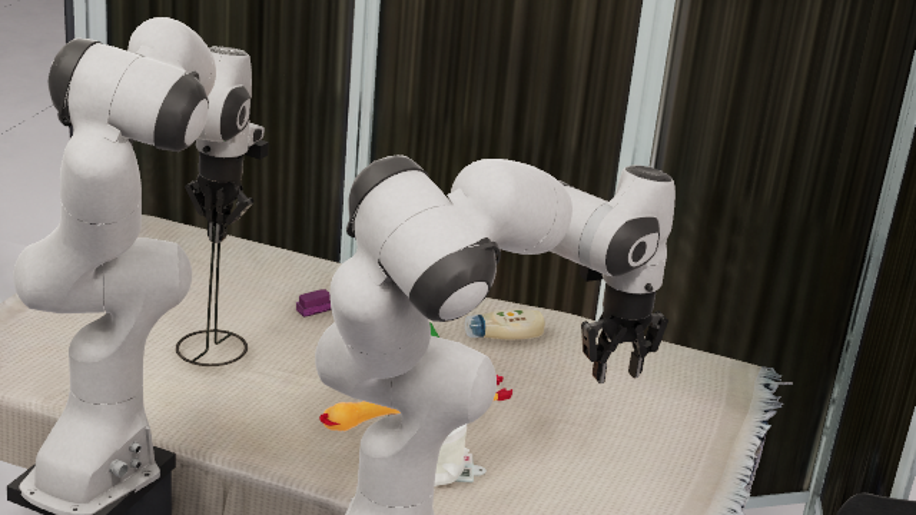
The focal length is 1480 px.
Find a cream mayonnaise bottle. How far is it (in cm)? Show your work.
Pixel: (514, 322)
Edge pixels: (480, 324), (545, 324)
Size in pixels = 545 − 480 = 65 px
Physical size ≈ 12.6 cm
Depth = focal length × physical size / size in pixels = 1480 × 12.6 / 65 = 286.9 cm
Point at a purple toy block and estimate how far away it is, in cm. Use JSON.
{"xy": [307, 306], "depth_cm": 283.3}
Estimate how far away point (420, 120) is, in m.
3.149
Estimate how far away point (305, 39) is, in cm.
311.4
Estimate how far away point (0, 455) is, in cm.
257.8
